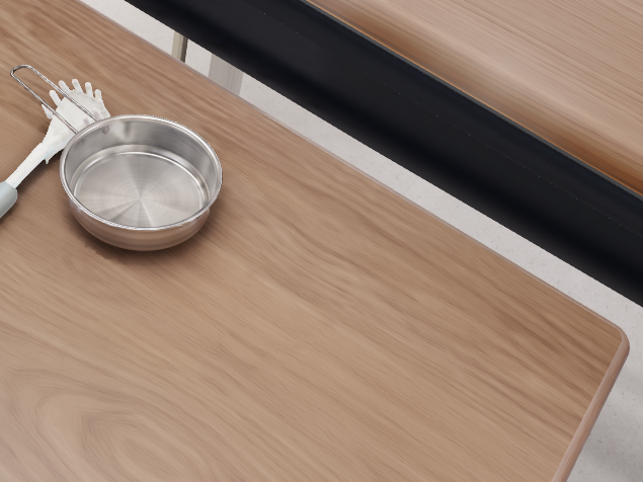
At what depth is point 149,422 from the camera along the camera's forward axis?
19.08 inches

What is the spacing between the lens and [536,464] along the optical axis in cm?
52.1

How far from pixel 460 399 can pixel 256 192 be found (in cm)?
18.6

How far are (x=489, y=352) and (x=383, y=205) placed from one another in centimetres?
12.5

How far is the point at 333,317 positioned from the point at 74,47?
0.278 metres

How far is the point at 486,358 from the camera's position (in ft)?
1.839

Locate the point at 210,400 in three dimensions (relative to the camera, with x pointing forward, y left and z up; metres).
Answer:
(0.501, 0.060, -0.086)

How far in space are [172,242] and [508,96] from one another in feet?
0.729

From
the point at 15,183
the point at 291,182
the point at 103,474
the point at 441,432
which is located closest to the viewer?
the point at 103,474

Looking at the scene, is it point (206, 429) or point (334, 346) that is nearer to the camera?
point (206, 429)

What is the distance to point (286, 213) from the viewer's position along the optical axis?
1.972ft

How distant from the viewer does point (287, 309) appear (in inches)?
21.72

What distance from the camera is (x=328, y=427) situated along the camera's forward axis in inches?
19.93

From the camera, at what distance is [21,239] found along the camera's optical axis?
21.33 inches

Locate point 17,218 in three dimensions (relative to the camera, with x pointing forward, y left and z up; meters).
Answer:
(0.551, 0.180, 0.013)

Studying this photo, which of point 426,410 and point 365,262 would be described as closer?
point 426,410

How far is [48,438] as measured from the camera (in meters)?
0.466

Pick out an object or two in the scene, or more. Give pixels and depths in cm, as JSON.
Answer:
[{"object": "silver metal saucepan", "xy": [151, 165], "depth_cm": 59.9}]
